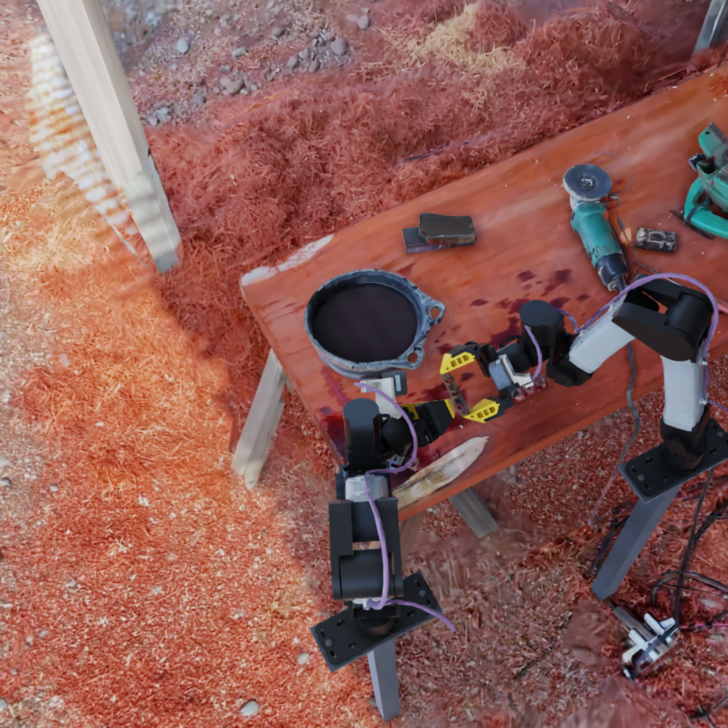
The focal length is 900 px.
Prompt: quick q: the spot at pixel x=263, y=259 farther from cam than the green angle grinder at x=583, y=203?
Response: yes

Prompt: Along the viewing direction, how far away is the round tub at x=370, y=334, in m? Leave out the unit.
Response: 1.75

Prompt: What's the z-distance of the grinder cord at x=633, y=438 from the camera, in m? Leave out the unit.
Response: 1.79

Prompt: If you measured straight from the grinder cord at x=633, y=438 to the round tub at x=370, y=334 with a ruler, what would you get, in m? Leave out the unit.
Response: 0.56

